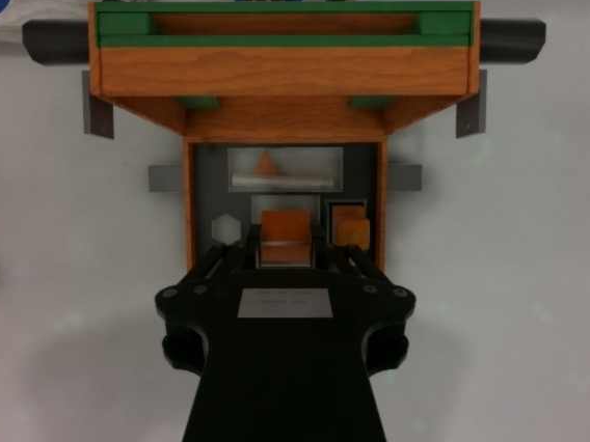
**Let me know the depth of the tent at (278, 233). Use cm.**
17.6 centimetres.

**Along the viewing direction, how far away is the case at (371, 62)? Use cm.**
9.6 centimetres.

**Give the depth of pixel (104, 228) relative to the camera. Use cm.**
20.9 centimetres.

